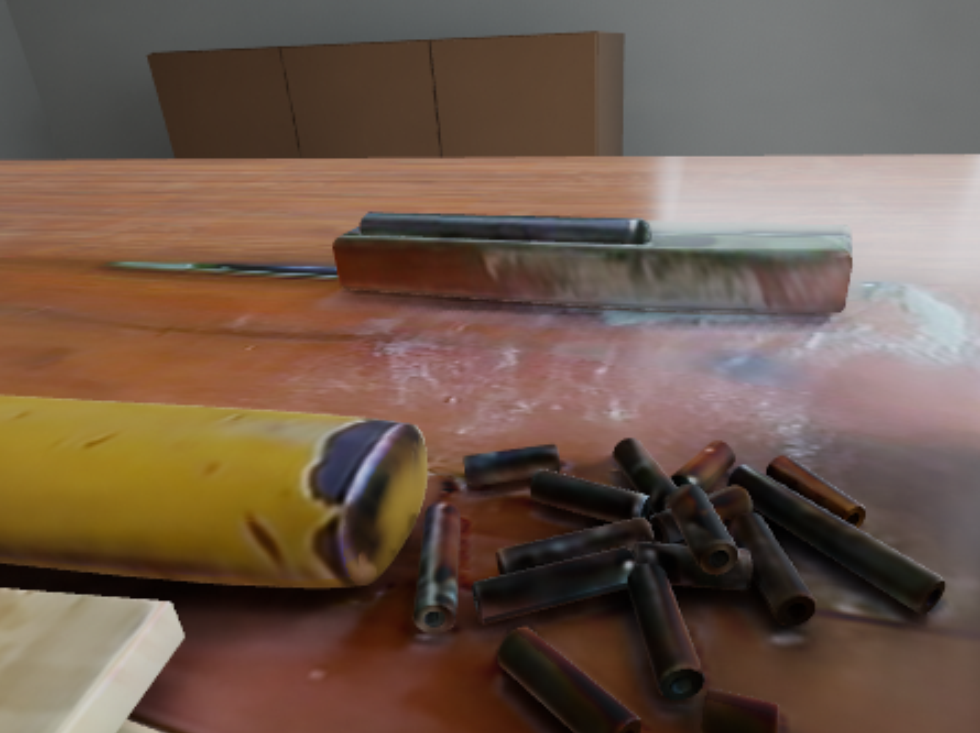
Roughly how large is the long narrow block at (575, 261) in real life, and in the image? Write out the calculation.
Real span: about 13.5 cm
Edges: (334, 254), (852, 271)
Span in pixels = sqrt((852 - 334)^2 + (271 - 254)^2) = 518 px
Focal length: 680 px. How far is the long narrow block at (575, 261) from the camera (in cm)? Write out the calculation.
Distance = focal length * real span / span in pixels = 680 * 13.5 / 518 = 17.7 cm
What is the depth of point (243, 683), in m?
0.075
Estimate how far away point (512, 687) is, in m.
0.074
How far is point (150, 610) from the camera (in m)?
0.071
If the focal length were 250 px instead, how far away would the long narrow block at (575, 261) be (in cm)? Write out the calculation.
Distance = focal length * real span / span in pixels = 250 * 13.5 / 518 = 6.5 cm
